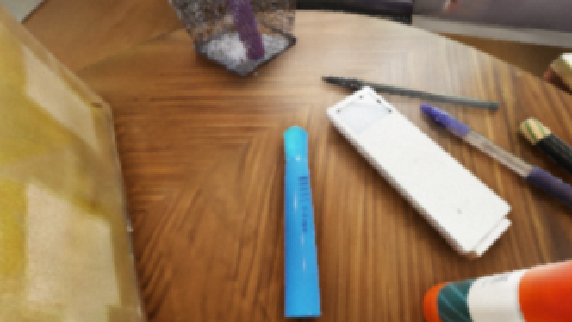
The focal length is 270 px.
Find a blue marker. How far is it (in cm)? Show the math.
Position in the image: (297, 272)
Edge pixels: (294, 156), (303, 316)
Apparent size = sqrt((303 - 294)^2 + (316 - 156)^2) = 160 px
Real size ≈ 9.1 cm
Depth = focal length * real size / apparent size = 270 * 9.1 / 160 = 15.4 cm
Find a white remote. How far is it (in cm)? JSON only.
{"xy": [360, 119], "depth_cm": 20.2}
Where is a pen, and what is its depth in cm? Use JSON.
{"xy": [543, 178], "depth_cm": 18.0}
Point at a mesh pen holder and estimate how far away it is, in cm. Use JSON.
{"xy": [212, 49], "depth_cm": 26.4}
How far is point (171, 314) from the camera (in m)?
0.150
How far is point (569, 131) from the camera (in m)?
0.212
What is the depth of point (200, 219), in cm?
17.8
